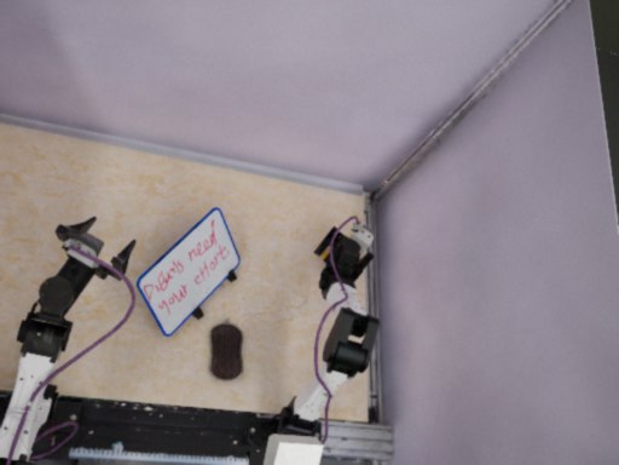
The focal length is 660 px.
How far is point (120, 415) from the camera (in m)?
1.602
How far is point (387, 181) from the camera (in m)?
2.090
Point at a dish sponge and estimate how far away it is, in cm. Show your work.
Position in the image: (221, 369)
Edge pixels: (225, 319), (225, 381)
Apparent size = 381 − 319 = 62 px
Physical size ≈ 16.6 cm
Distance = focal length × physical size ÷ apparent size = 660 × 16.6 ÷ 62 = 176.7 cm
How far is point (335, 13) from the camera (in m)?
1.457
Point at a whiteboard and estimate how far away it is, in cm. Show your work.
Position in the image: (208, 239)
Edge pixels: (150, 311), (229, 232)
Apparent size = √((229 − 150)² + (311 − 232)²) = 112 px
Physical size ≈ 29.9 cm
Distance = focal length × physical size ÷ apparent size = 660 × 29.9 ÷ 112 = 176.2 cm
